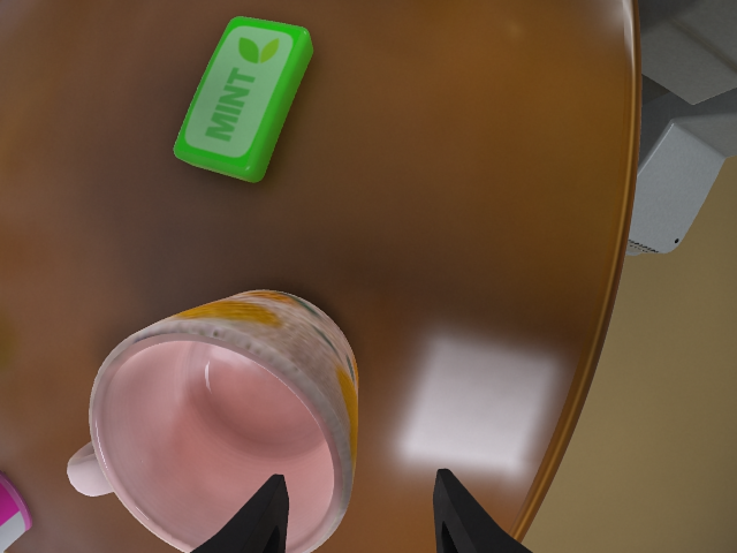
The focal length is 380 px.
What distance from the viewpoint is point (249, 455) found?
0.180 m

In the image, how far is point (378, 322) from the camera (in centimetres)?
19.6

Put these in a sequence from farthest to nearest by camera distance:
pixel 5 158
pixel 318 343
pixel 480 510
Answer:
pixel 5 158 > pixel 318 343 > pixel 480 510

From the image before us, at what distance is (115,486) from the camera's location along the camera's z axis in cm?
10.2

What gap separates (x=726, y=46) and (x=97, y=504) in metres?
0.698

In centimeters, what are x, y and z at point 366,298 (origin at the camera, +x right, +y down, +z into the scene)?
(-0.1, 1.1, 19.5)

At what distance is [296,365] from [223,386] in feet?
0.353

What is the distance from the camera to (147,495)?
0.113 metres

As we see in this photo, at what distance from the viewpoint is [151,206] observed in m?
0.191

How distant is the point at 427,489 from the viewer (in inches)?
8.00

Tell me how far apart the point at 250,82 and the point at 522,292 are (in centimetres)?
17.7

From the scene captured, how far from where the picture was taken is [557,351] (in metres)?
0.198

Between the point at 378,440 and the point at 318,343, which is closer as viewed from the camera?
the point at 318,343

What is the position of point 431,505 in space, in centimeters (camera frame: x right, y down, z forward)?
(3.9, 14.0, 20.4)

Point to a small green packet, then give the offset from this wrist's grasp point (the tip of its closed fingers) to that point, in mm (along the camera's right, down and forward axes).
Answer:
[234, 113], offset (-62, -138, 67)

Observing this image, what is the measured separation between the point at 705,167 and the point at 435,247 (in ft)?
2.244

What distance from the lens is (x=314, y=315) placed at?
0.558 feet

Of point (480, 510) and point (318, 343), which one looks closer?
point (480, 510)
